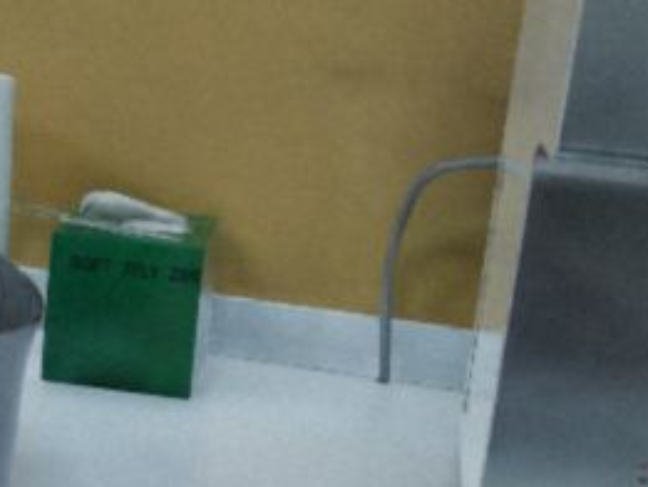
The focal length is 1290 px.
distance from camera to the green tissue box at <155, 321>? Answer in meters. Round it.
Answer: About 0.94 m.
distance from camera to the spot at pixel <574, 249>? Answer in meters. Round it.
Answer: About 0.68 m.
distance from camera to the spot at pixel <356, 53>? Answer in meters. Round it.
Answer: About 1.04 m.
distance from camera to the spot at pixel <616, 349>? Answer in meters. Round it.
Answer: About 0.68 m.
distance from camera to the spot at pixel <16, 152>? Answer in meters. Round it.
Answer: About 1.08 m.
